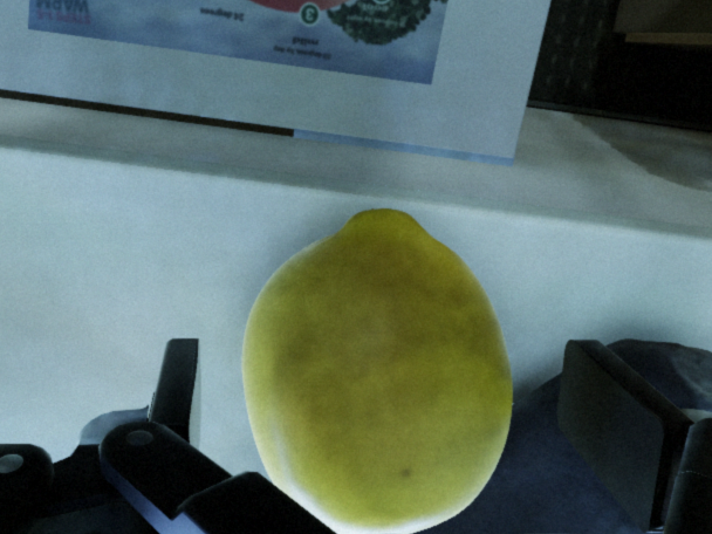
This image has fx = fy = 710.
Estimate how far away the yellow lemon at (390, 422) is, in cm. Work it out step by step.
Actual span ≈ 6.6 cm
Edge pixels: (328, 235), (426, 528)
Apparent span = √((426 - 328)² + (528 - 235)²) = 309 px
Depth = focal length · actual span / apparent span = 710 · 6.6 / 309 = 15.2 cm
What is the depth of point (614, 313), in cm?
20.8
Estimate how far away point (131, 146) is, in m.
0.28
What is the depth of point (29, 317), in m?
0.20
